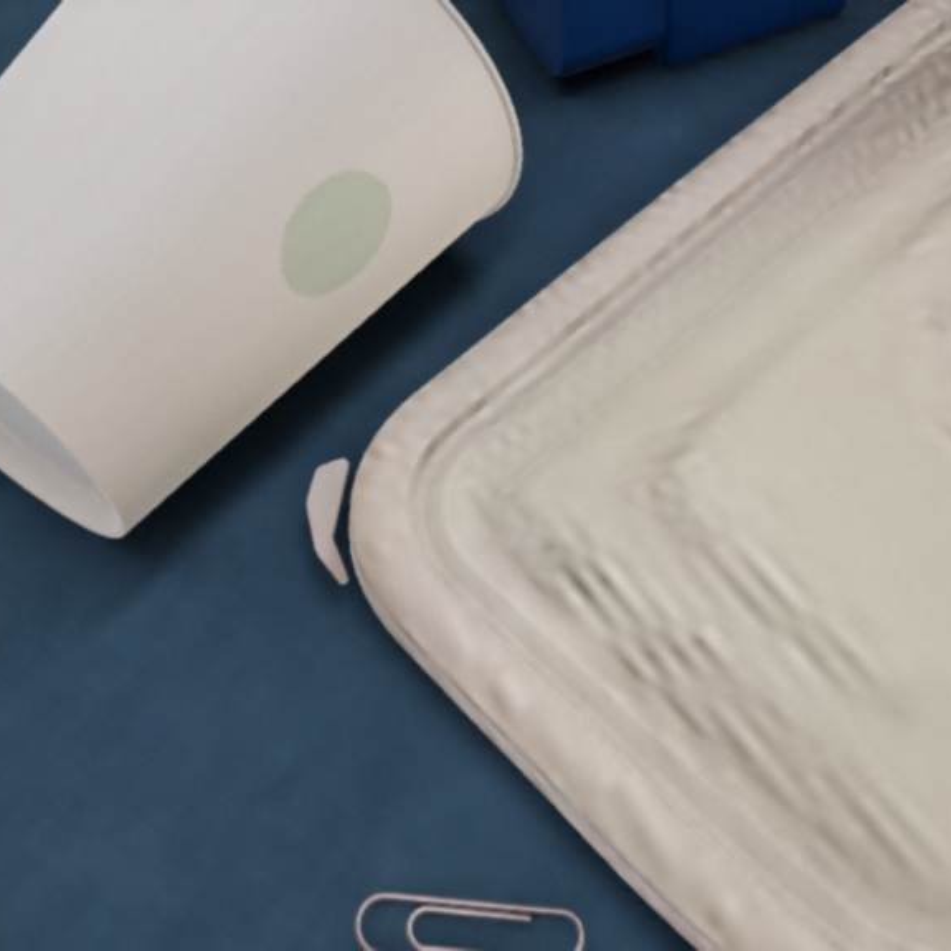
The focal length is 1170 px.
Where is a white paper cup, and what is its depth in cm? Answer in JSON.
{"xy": [231, 243], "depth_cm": 15.3}
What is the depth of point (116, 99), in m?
0.153
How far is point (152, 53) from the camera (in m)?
0.155
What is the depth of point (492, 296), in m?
0.201
